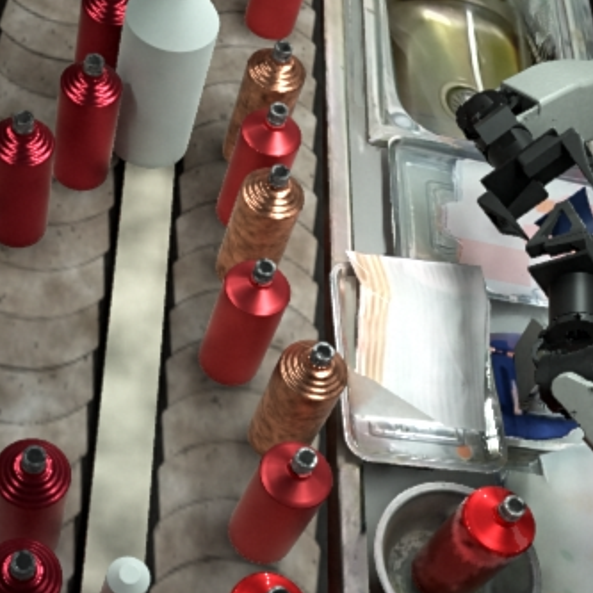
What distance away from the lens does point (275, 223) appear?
4.448 feet

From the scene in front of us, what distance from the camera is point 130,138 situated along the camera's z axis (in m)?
1.49

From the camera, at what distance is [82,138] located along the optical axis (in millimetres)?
1420

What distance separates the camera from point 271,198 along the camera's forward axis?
4.418 feet

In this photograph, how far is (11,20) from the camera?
5.435 feet

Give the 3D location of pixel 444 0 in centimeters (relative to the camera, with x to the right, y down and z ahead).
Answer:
(25.5, -51.9, 207.4)

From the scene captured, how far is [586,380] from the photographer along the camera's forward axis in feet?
3.80

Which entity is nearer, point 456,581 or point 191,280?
point 456,581

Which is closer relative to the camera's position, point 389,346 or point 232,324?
point 232,324

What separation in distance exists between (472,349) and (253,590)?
0.56 m

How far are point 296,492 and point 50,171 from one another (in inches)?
20.05

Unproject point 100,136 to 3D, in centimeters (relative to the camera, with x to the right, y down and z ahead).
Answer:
(-25.2, -20.5, 142.6)

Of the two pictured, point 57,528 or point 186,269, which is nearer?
point 57,528

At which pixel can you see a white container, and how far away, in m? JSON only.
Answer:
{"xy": [162, 89], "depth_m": 1.415}

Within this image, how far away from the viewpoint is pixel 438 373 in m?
1.47

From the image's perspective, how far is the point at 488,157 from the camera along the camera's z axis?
1458 millimetres

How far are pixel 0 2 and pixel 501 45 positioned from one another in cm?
88.2

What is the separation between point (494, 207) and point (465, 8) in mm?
819
